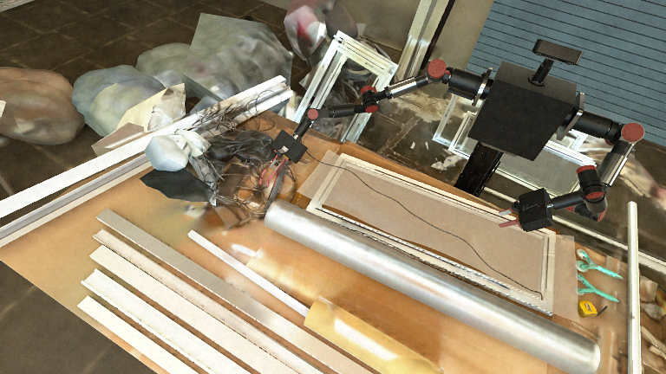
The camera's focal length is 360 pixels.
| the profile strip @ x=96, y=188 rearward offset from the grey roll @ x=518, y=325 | 0.26 meters. |
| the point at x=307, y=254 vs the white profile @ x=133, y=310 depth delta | 0.20 meters. |
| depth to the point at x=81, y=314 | 1.19 meters. |
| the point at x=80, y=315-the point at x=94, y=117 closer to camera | The point at x=80, y=315. |
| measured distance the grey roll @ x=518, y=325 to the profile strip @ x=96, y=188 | 1.64 meters. |
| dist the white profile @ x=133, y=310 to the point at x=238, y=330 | 0.36 meters. |
